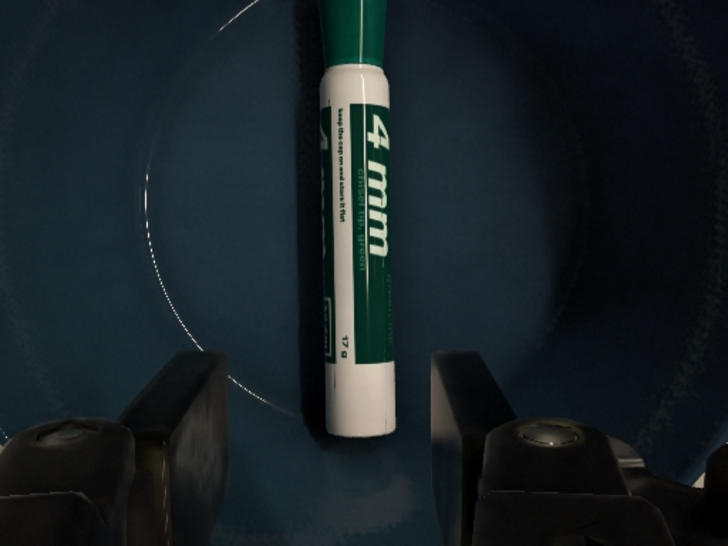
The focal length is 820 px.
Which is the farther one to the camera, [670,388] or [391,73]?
[391,73]

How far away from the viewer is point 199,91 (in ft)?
0.724

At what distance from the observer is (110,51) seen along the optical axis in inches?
7.77

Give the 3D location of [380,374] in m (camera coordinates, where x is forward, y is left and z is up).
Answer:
(0.203, -0.004, -0.025)

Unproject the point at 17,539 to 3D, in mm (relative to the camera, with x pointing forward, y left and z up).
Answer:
(47, 20, -15)

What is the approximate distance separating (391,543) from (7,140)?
0.397 ft

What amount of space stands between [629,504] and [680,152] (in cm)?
15.3

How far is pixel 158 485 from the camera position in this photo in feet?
0.277

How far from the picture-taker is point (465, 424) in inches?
3.44

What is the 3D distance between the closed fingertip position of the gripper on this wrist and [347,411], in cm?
8.1

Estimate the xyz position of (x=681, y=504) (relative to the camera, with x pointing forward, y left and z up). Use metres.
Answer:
(0.074, -0.029, -0.021)

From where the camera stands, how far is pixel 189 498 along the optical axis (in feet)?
0.309

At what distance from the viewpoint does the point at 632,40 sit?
0.190 meters

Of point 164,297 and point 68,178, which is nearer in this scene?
point 68,178

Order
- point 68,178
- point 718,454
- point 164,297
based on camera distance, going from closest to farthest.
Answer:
1. point 718,454
2. point 68,178
3. point 164,297

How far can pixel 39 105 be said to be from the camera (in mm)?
184

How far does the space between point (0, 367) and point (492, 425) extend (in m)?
0.118

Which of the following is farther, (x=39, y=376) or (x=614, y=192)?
(x=614, y=192)

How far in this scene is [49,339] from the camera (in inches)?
7.11

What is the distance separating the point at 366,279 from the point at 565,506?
152 mm

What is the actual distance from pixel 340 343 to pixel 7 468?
138 mm

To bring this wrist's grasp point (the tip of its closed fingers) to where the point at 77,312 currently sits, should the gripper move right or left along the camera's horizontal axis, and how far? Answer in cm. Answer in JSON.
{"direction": "left", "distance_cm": 6.2}

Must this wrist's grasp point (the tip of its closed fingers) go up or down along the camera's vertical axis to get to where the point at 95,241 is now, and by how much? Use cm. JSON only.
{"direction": "up", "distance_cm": 2.9}

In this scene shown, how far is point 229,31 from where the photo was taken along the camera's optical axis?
220 millimetres

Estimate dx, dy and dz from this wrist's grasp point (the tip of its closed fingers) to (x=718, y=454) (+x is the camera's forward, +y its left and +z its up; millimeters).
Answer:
(-50, -36, 6)

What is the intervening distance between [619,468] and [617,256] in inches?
5.77

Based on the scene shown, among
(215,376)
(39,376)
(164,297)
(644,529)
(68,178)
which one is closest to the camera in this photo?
(644,529)
